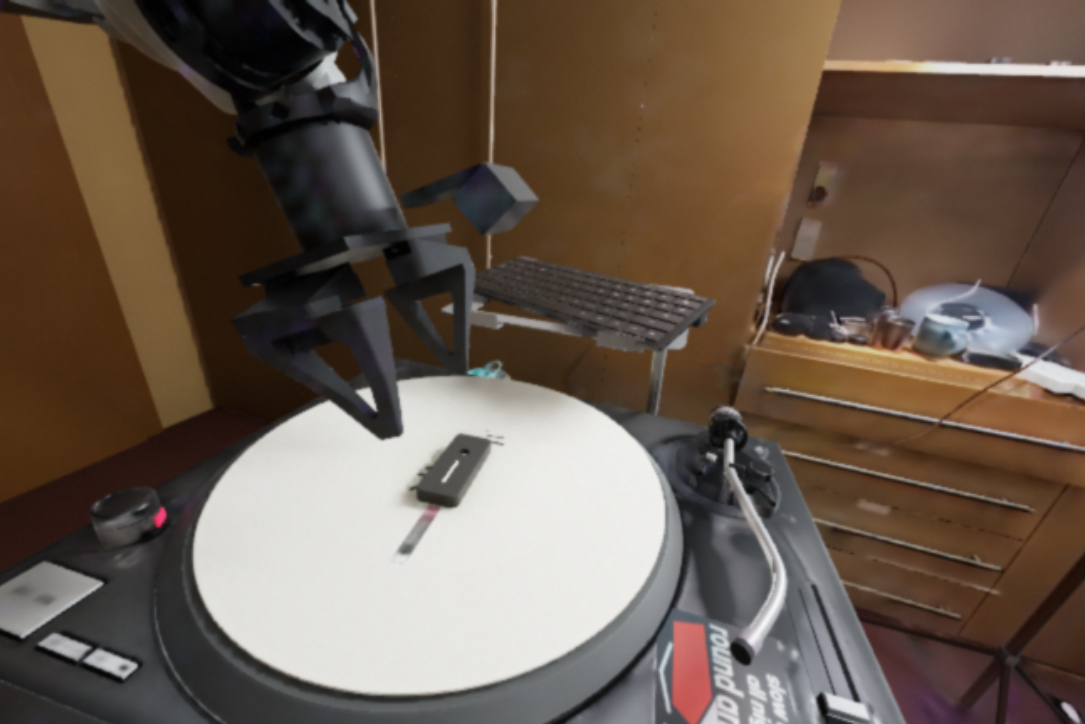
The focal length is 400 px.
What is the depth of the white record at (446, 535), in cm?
22.9
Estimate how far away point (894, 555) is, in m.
1.18
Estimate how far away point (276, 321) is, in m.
0.18
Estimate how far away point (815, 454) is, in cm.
114.8
